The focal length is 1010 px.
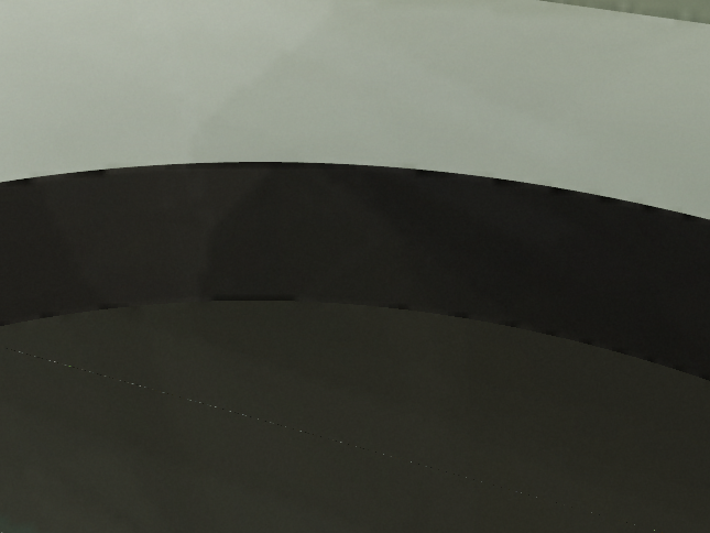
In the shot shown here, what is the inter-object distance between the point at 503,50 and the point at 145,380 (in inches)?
0.80

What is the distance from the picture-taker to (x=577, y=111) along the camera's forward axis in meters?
0.020

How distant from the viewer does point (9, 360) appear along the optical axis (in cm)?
3.9

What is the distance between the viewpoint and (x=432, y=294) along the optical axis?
18mm

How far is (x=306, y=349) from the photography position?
0.033 m

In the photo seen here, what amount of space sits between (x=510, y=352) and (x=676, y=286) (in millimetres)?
12

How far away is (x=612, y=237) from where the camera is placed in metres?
0.020

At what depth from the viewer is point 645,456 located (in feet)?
0.102

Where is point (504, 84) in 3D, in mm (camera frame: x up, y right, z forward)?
(4, 3, 21)

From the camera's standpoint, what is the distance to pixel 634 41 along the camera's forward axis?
0.023 metres

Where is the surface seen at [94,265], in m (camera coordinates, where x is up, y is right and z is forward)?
(0.000, -0.005, 0.018)

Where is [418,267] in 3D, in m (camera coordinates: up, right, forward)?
(0.000, 0.001, 0.019)

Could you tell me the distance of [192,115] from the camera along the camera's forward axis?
0.063 ft

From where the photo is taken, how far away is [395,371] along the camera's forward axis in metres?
0.032
